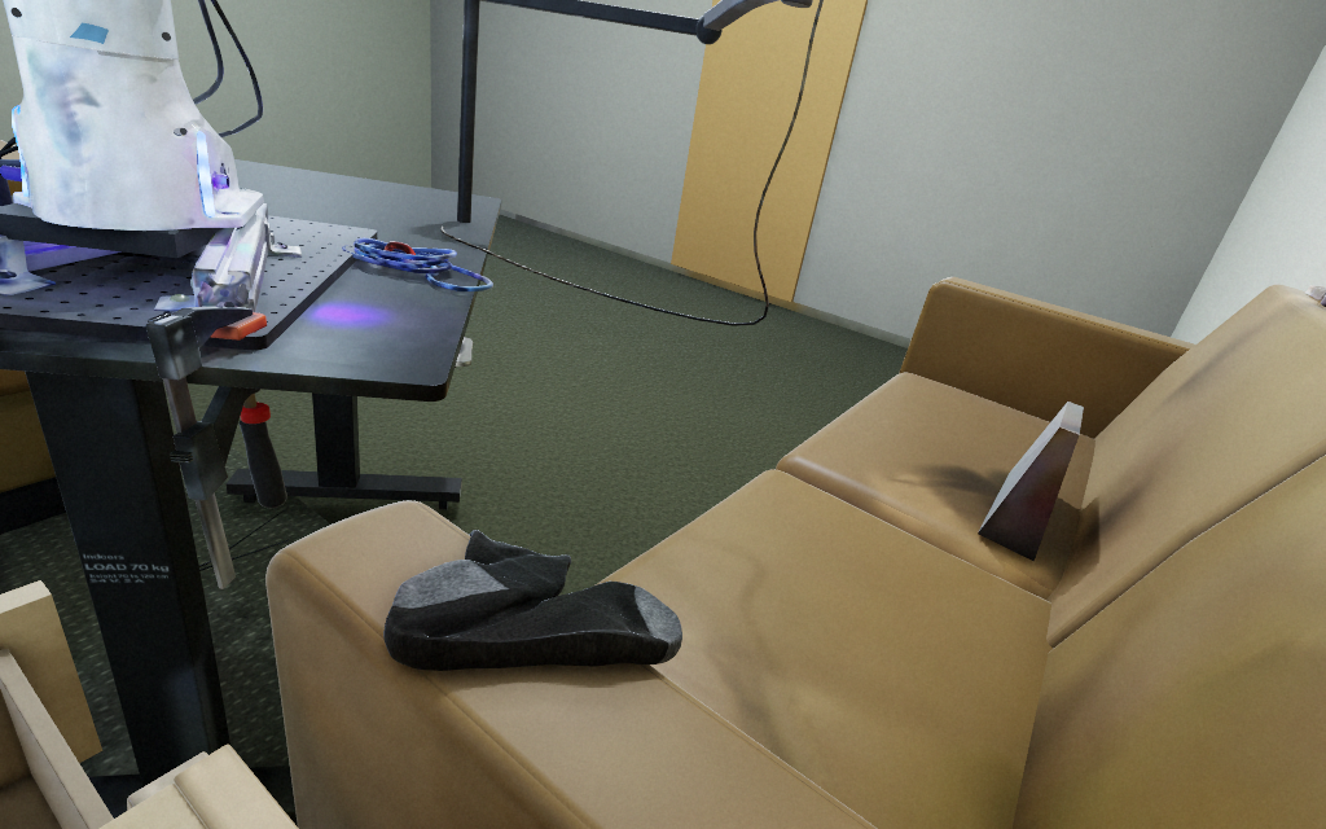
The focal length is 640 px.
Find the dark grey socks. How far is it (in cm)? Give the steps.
Pixel: (490, 614)
Edges: (393, 602), (652, 595)
Size in pixels = √((652 - 393)² + (602 - 595)²) = 259 px
Actual size ≈ 15.1 cm
Depth = focal length · actual size / size in pixels = 640 · 15.1 / 259 = 37.3 cm
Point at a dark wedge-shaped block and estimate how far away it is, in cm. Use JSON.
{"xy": [1035, 500], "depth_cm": 94.1}
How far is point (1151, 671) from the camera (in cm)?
56.3
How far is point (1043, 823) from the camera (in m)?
0.54
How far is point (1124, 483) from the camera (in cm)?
103.5
